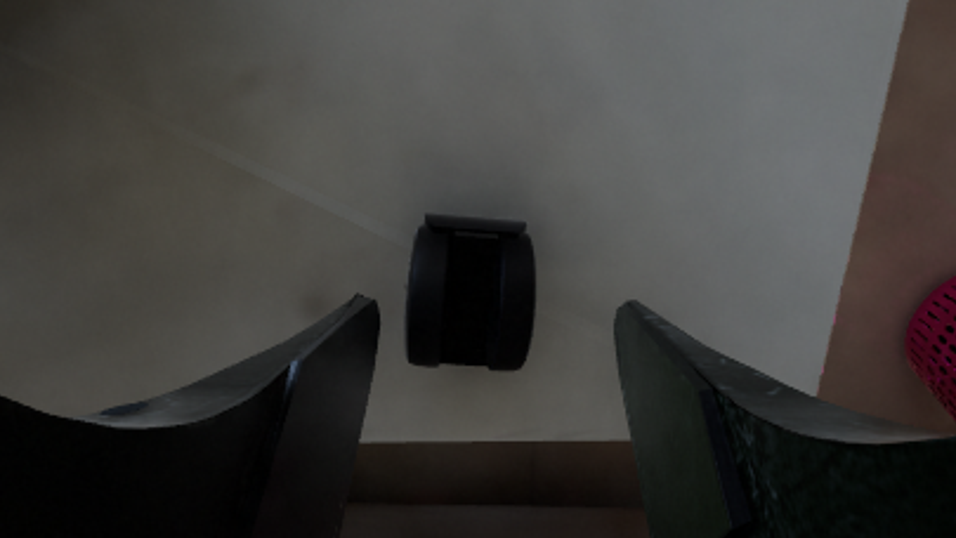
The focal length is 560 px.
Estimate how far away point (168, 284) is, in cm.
21.1
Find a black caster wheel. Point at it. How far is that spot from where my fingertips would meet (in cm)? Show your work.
Where the fingertips would meet: pixel (493, 296), depth ≈ 14.4 cm
Black caster wheel: pixel (466, 263), depth ≈ 15.7 cm
Forward = object depth - fingertip depth = 15.7 - 14.4 = 1.3 cm
Right of the fingertips ≈ -0.7 cm
Down from the fingertips ≈ -0.8 cm
Distance = √(forward² + right² + down²) = √(1.3² + (-0.7)² + (-0.8)²) = 1.7 cm
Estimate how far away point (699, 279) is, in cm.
20.5
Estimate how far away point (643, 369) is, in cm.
12.0
